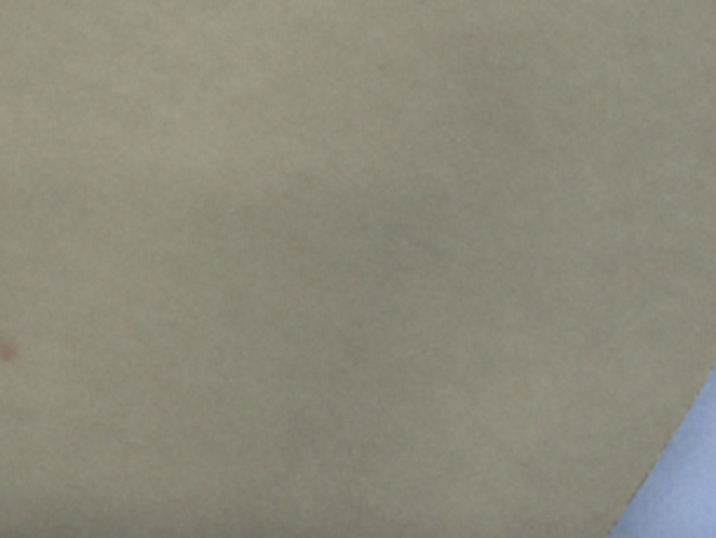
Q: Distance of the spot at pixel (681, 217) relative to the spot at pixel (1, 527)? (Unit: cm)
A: around 6.9 cm
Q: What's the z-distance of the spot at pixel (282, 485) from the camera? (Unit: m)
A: around 0.133 m
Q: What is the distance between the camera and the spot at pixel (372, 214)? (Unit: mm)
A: around 142 mm
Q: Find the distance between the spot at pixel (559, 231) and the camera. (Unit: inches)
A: around 5.7 in
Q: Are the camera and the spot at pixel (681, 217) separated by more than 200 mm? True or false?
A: false
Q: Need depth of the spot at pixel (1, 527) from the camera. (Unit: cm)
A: around 12.7 cm
